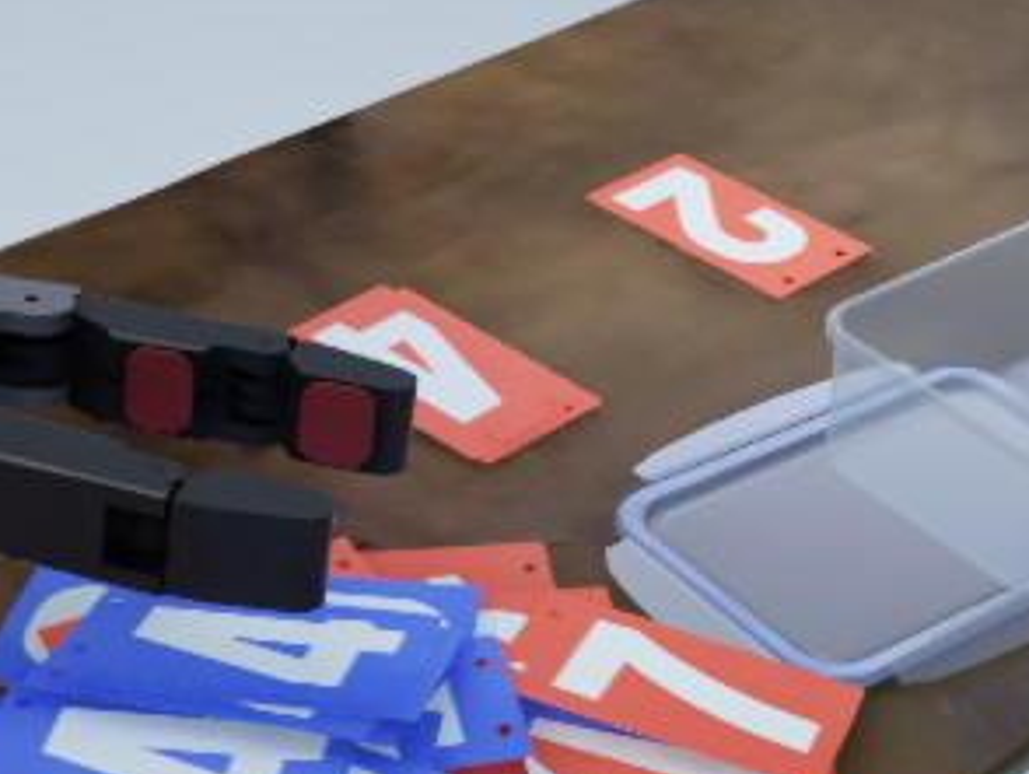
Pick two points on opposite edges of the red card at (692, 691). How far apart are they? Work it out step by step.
Actual span ≈ 14.0 cm
Endpoints: (515, 634), (843, 741)
Span in the image = √((843 − 515)² + (741 − 634)²) = 345 px
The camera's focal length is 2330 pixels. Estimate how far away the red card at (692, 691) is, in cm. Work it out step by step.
Depth = focal length × actual span ÷ span in the image = 2330 × 14.0 ÷ 345 = 94.6 cm
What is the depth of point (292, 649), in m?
0.915
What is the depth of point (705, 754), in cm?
90.7
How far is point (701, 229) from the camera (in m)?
1.257
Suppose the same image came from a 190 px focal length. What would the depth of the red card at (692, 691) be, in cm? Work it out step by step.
Depth = focal length × actual span ÷ span in the image = 190 × 14.0 ÷ 345 = 7.7 cm
